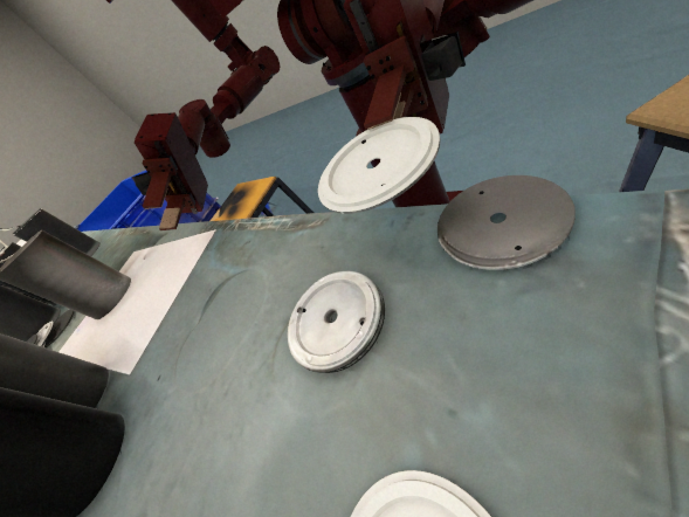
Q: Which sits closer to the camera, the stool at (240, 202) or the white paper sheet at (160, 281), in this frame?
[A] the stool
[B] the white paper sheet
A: B
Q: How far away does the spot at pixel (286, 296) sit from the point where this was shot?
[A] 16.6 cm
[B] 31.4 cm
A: B
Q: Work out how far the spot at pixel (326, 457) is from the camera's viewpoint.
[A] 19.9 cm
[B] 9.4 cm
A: A
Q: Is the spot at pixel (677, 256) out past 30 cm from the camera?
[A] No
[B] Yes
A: A
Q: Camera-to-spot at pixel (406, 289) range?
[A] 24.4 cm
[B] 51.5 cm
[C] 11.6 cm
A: A
